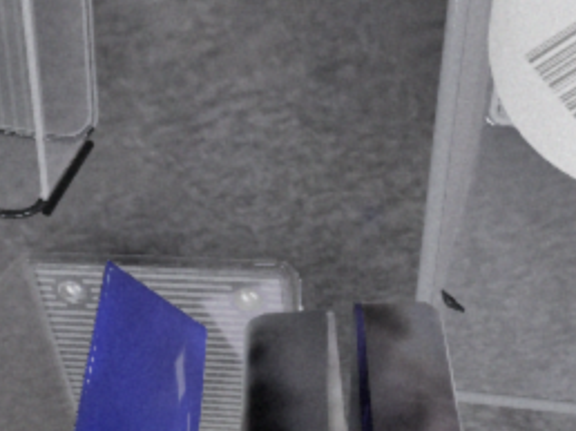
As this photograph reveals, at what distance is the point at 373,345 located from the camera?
0.071 metres

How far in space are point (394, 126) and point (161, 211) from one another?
6.7 centimetres

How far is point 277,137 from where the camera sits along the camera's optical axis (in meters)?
0.247

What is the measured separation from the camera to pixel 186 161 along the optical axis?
255 millimetres

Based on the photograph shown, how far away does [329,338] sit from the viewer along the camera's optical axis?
7.3 centimetres

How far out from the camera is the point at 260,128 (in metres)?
0.247

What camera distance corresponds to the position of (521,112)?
20.5 centimetres

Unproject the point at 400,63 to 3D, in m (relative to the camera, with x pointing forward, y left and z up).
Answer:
(0.230, -0.026, 0.034)

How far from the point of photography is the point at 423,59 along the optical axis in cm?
22.8

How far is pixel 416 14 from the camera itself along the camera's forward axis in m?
0.222

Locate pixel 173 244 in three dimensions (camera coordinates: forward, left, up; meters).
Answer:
(0.274, 0.032, -0.008)

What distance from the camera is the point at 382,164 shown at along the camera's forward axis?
24.8cm

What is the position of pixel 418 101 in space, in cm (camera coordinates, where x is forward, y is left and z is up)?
(23.5, -3.0, 2.6)
